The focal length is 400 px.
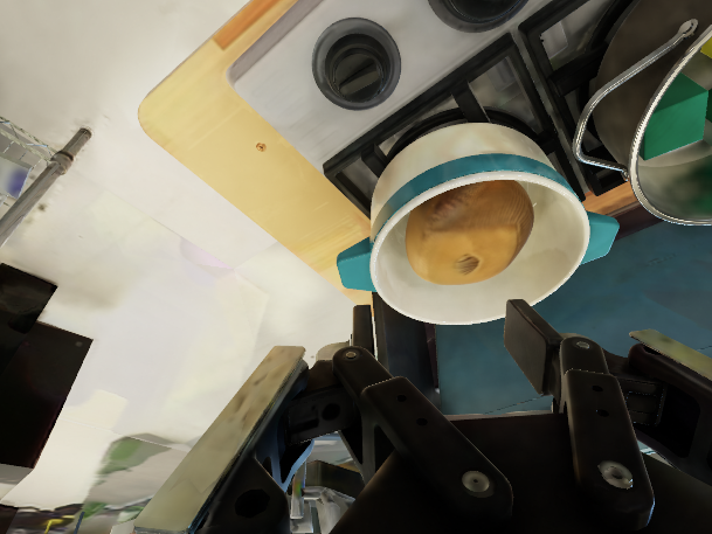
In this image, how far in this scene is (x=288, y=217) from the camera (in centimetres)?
33.0

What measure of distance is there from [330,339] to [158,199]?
77.4cm

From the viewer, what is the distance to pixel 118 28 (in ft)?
2.46

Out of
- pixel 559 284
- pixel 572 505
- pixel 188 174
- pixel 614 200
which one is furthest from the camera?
pixel 188 174

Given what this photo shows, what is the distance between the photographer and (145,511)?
0.07m

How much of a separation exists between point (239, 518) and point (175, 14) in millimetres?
874

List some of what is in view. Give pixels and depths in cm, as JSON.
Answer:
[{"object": "stove knob", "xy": [368, 75], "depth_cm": 20.8}]

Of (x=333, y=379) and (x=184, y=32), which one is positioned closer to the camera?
(x=333, y=379)

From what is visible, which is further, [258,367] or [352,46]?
[352,46]

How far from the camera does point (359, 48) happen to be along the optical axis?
0.21 m

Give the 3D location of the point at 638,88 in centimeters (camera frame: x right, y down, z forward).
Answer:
(12.4, -7.8, 16.7)

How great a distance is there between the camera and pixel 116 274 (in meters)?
1.24

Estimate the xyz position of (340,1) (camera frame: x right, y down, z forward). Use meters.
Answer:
(-0.007, -0.135, 0.203)

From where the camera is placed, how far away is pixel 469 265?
23.8cm

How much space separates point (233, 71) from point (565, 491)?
250 millimetres

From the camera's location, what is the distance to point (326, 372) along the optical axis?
123mm

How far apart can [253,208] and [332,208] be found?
62 mm

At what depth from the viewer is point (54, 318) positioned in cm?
139.2
